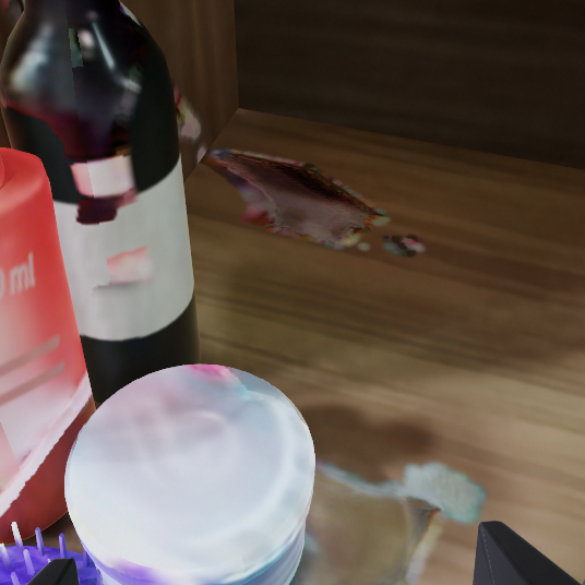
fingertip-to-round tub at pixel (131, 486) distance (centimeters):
21
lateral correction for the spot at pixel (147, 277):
left
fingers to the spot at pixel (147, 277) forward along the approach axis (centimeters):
24
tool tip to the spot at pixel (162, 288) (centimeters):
26
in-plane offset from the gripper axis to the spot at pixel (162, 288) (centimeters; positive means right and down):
[-5, 7]
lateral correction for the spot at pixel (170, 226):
left
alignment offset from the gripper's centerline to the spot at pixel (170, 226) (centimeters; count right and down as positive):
[-4, 4]
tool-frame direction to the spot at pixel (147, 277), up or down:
down
